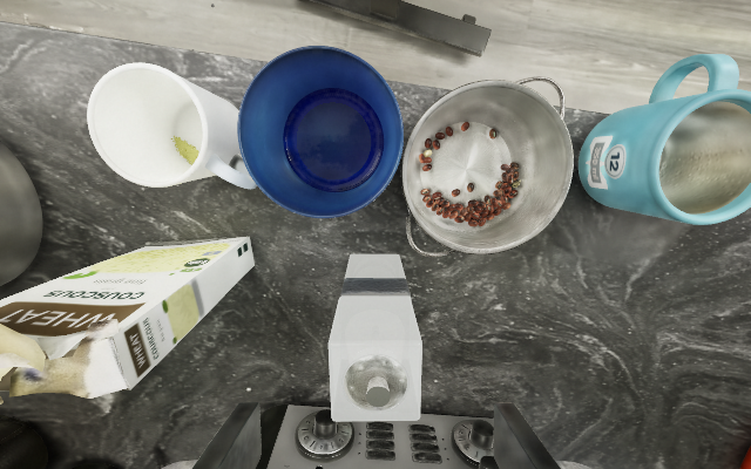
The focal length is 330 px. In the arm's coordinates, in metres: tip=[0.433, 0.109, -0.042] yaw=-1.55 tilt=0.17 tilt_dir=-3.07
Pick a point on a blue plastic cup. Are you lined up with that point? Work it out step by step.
Blue plastic cup: at (318, 133)
Going straight down, the gripper lands at: (375, 366)
Gap right in the picture ≈ -0.038 m
Gap up in the picture ≈ 0.116 m
Picture right, in the arm's axes = (cos(yaw), sin(yaw)) = (cos(-1.55), sin(-1.55)) = (0.021, -1.000)
Picture up, in the arm's axes = (-sin(yaw), cos(yaw)) = (1.000, 0.021)
Move = gap right × picture right + gap up × picture up = -0.038 × (0.021, -1.000) + 0.116 × (1.000, 0.021) = (0.115, 0.040) m
Target = tip + move = (0.433, 0.109) + (0.115, 0.040) = (0.548, 0.149) m
Length of the move = √(0.115² + 0.040²) = 0.122 m
Lined up (within 0.02 m)? 0.122 ≥ 0.02, so no
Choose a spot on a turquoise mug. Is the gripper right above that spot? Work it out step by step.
Turquoise mug: at (618, 156)
Going straight down, the gripper lands at: (375, 366)
Gap right in the picture ≈ 0.172 m
Gap up in the picture ≈ 0.099 m
Picture right, in the arm's axes = (cos(yaw), sin(yaw)) = (cos(-1.55), sin(-1.55)) = (0.021, -1.000)
Picture up, in the arm's axes = (-sin(yaw), cos(yaw)) = (1.000, 0.021)
Move = gap right × picture right + gap up × picture up = 0.172 × (0.021, -1.000) + 0.099 × (1.000, 0.021) = (0.103, -0.170) m
Target = tip + move = (0.433, 0.109) + (0.103, -0.170) = (0.536, -0.061) m
Length of the move = √(0.103² + (-0.170)²) = 0.199 m
Lined up (within 0.02 m)? 0.199 ≥ 0.02, so no
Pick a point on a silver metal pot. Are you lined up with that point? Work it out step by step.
Silver metal pot: at (534, 127)
Going straight down, the gripper lands at: (375, 366)
Gap right in the picture ≈ 0.126 m
Gap up in the picture ≈ 0.122 m
Picture right, in the arm's axes = (cos(yaw), sin(yaw)) = (cos(-1.55), sin(-1.55)) = (0.021, -1.000)
Picture up, in the arm's axes = (-sin(yaw), cos(yaw)) = (1.000, 0.021)
Move = gap right × picture right + gap up × picture up = 0.126 × (0.021, -1.000) + 0.122 × (1.000, 0.021) = (0.125, -0.123) m
Target = tip + move = (0.433, 0.109) + (0.125, -0.123) = (0.558, -0.014) m
Length of the move = √(0.125² + (-0.123)²) = 0.175 m
Lined up (within 0.02 m)? 0.175 ≥ 0.02, so no
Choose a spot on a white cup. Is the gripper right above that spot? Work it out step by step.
White cup: at (132, 144)
Going straight down, the gripper lands at: (375, 366)
Gap right in the picture ≈ -0.167 m
Gap up in the picture ≈ 0.108 m
Picture right, in the arm's axes = (cos(yaw), sin(yaw)) = (cos(-1.55), sin(-1.55)) = (0.021, -1.000)
Picture up, in the arm's axes = (-sin(yaw), cos(yaw)) = (1.000, 0.021)
Move = gap right × picture right + gap up × picture up = -0.167 × (0.021, -1.000) + 0.108 × (1.000, 0.021) = (0.104, 0.169) m
Target = tip + move = (0.433, 0.109) + (0.104, 0.169) = (0.537, 0.278) m
Length of the move = √(0.104² + 0.169²) = 0.198 m
Lined up (within 0.02 m)? 0.198 ≥ 0.02, so no
